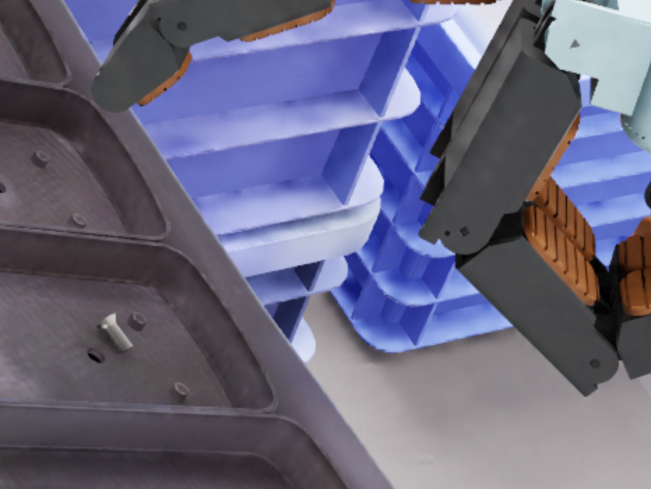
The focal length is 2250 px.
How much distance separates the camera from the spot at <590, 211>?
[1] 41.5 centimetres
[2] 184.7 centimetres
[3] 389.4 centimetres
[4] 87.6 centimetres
2
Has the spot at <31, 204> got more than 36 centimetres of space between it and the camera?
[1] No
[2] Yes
2
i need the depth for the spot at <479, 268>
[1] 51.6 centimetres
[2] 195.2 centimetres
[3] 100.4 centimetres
1
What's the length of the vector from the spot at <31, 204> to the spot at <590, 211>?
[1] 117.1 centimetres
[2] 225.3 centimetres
1
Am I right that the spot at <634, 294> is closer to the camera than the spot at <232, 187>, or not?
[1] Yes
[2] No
1
